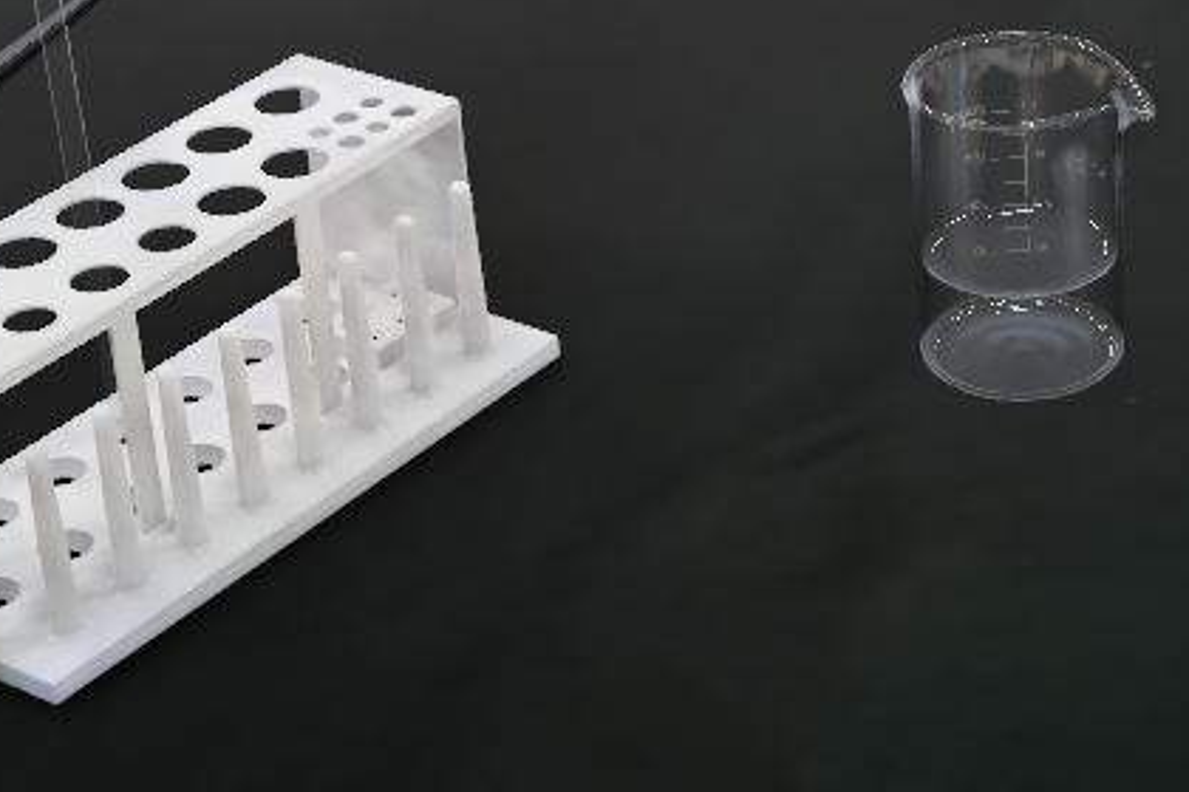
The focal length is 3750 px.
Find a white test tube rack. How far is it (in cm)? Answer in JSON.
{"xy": [389, 332], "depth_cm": 120.8}
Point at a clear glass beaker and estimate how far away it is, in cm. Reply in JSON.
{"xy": [986, 171], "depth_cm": 113.5}
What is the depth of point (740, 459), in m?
1.15
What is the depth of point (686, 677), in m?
1.05
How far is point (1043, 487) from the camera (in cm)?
112.7
